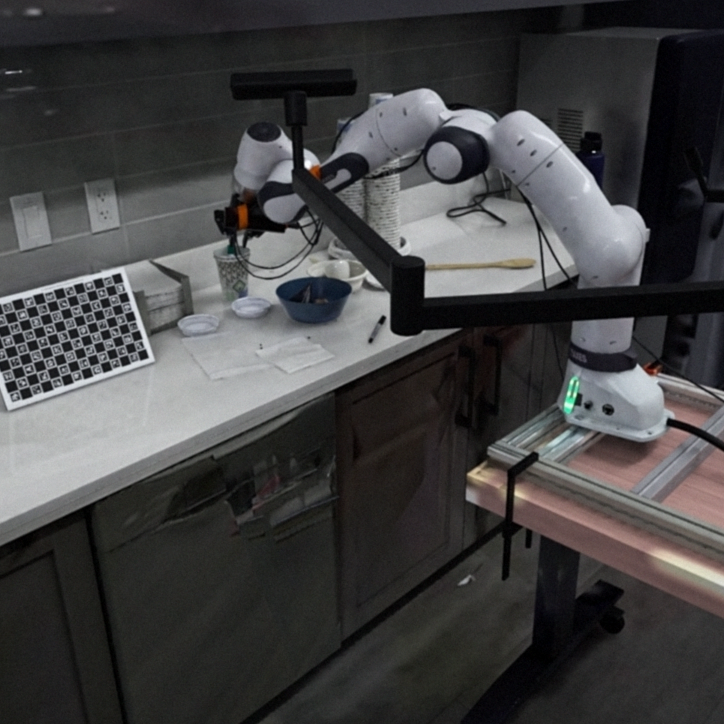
From the camera's point of view, is pixel <74, 380> or the dark blue bowl near <329, 286> farther away?

Of the dark blue bowl near <329, 286> and pixel <74, 380>, the more remote from the camera is the dark blue bowl near <329, 286>.

Not the pixel distance, the real one: how far is the dark blue bowl near <329, 286> from pixel <678, 680>?

The segment joining the dark blue bowl near <329, 286> and pixel <678, 680> has a length of 1.28m.

If I'm looking through this camera, how far away is the checkered calibration board near <85, 341>?

As far as I can tell, the checkered calibration board near <85, 341> is 1.65m from the camera.

